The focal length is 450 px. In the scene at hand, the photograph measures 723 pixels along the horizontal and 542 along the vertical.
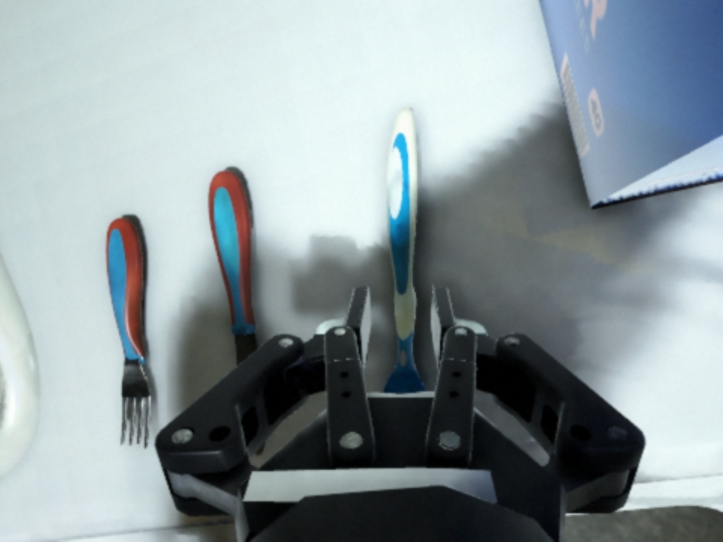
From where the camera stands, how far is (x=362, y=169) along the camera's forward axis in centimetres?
23.7

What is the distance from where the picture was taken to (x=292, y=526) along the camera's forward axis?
0.080m

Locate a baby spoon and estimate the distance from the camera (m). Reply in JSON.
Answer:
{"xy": [398, 228], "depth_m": 0.218}

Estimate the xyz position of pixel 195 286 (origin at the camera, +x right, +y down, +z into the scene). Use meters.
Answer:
(-0.095, 0.009, 0.269)

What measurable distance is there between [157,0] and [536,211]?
24.5 cm

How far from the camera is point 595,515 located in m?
1.025

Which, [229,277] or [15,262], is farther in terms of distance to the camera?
[15,262]

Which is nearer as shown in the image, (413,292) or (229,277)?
(413,292)

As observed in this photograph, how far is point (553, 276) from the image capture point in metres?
0.210

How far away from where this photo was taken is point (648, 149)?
0.114m

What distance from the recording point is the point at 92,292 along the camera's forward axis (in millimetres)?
290

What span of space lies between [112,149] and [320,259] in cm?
14.6

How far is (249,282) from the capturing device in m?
0.251

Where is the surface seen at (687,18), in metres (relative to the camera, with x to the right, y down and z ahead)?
(0.062, -0.048, 0.079)

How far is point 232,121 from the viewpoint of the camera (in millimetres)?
258

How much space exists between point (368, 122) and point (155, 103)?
5.08 inches

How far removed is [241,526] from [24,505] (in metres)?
0.287

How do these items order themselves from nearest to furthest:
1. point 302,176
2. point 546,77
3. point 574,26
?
point 574,26 → point 546,77 → point 302,176
